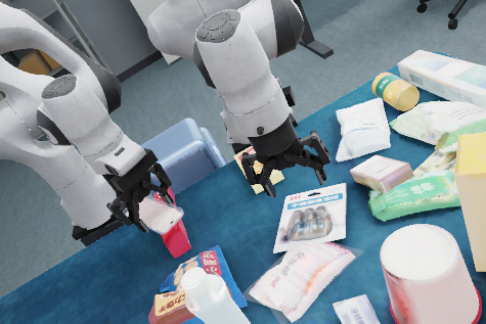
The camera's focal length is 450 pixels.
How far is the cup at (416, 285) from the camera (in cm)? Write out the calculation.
Real span: about 10.1 cm
Endpoints: (389, 296), (466, 266)
Span in pixels = sqrt((466 - 389)^2 + (296 - 266)^2) = 83 px
Depth = focal length * real span / span in pixels = 450 * 10.1 / 83 = 54.8 cm
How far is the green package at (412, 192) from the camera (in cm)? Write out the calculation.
Real span: about 5.9 cm
Endpoints: (409, 178), (416, 212)
Span in pixels = sqrt((416 - 409)^2 + (212 - 178)^2) = 35 px
Depth = focal length * real span / span in pixels = 450 * 5.9 / 35 = 75.9 cm
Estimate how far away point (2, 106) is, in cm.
105.0
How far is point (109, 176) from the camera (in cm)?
85.9
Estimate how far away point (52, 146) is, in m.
1.128
